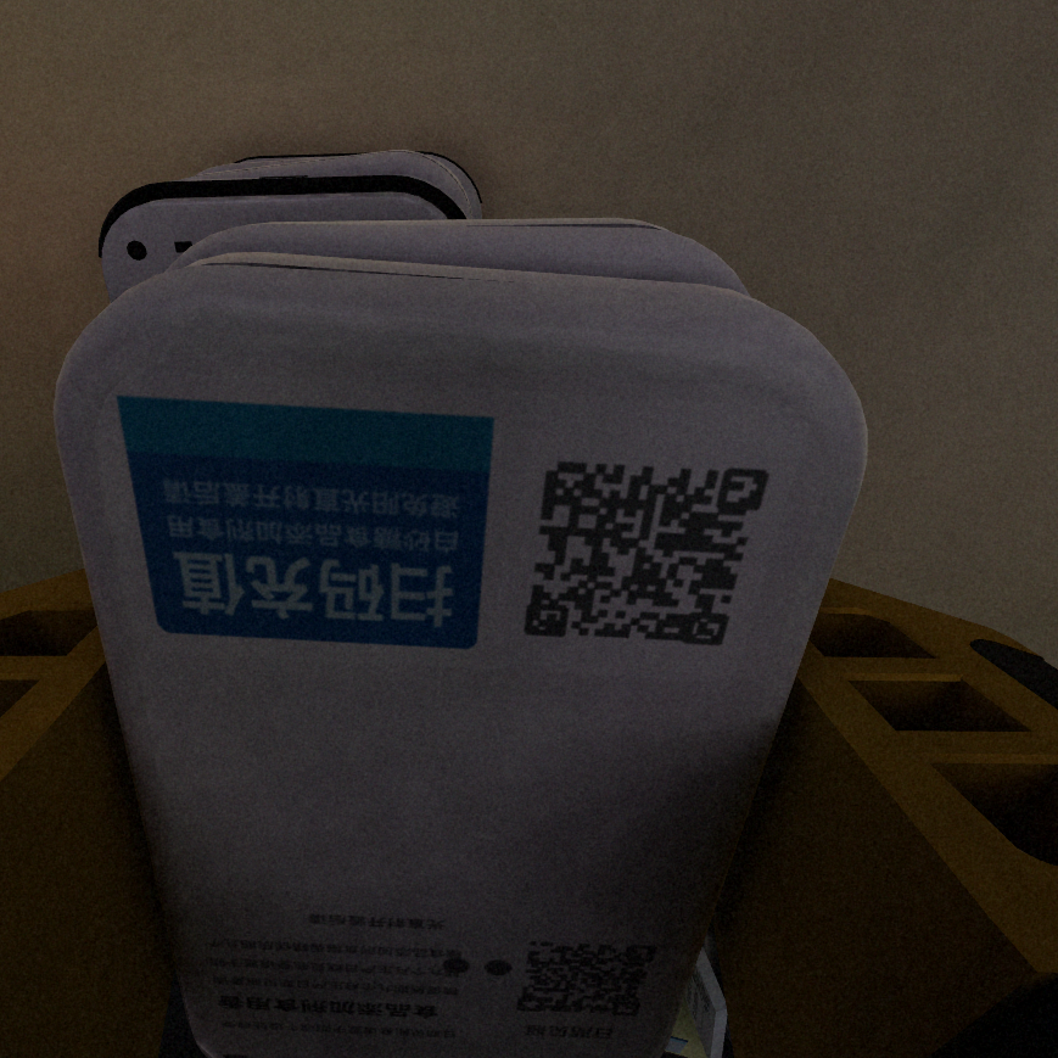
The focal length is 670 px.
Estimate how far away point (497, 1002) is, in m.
0.075
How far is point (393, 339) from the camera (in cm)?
4.3
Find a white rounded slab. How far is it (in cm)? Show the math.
Position in the image: (354, 600)
Endpoints: (106, 662), (800, 662)
Apparent size = 800 - 106 = 694 px
Actual size ≈ 5.6 cm
Depth = focal length · actual size / apparent size = 670 · 5.6 / 694 = 5.4 cm
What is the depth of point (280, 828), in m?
0.063
